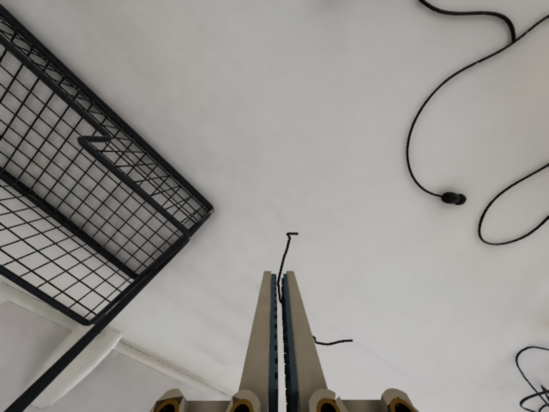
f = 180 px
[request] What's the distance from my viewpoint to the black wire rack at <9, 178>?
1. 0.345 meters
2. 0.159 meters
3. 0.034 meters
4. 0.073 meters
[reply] 2.
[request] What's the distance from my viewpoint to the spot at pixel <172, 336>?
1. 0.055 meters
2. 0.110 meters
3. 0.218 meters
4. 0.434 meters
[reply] 3.
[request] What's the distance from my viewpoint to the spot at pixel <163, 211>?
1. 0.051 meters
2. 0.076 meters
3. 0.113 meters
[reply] 3.
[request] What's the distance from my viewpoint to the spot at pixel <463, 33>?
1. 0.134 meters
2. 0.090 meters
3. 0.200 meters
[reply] 1.
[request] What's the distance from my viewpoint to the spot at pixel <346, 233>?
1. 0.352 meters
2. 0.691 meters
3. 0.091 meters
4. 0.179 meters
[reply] 4.
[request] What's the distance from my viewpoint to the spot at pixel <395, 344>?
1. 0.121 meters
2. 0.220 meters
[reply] 2.
